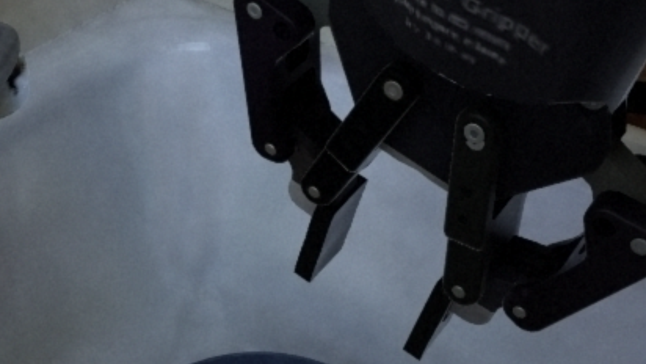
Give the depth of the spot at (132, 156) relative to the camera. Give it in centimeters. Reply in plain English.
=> Depth: 60.9 cm.
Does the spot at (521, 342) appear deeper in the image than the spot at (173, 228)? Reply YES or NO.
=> NO
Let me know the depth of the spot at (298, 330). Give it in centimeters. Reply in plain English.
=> It's roughly 64.1 cm from the lens.
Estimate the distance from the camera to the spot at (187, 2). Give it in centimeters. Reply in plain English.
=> Maybe 61.3 cm.
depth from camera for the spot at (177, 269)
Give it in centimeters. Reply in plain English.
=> About 66.3 cm.
